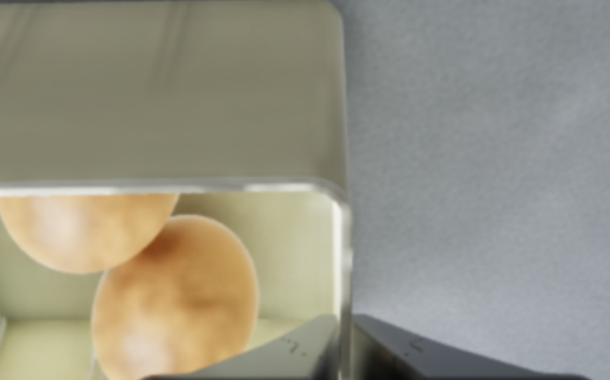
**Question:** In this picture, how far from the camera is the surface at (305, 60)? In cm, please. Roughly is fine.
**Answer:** 19 centimetres

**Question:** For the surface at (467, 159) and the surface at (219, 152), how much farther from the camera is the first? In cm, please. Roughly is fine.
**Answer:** 8 centimetres

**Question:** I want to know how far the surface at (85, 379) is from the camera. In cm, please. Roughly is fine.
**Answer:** 28 centimetres

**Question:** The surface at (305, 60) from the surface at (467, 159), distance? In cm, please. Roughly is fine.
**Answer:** 7 centimetres

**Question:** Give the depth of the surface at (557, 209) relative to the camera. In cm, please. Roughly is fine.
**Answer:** 26 centimetres

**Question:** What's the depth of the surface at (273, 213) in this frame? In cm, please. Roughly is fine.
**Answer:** 26 centimetres

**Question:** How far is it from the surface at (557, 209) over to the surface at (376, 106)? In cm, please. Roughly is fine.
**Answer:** 6 centimetres

